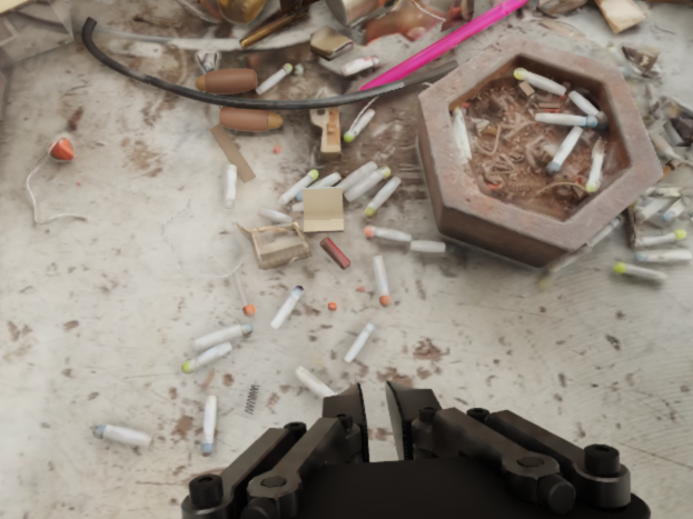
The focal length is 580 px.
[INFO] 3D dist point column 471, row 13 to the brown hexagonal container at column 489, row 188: 13.1 cm.
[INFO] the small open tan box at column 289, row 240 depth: 30.9 cm.
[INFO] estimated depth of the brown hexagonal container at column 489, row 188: 28.5 cm.
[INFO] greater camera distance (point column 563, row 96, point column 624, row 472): Point column 563, row 96.
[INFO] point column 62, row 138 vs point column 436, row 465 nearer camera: Point column 436, row 465.
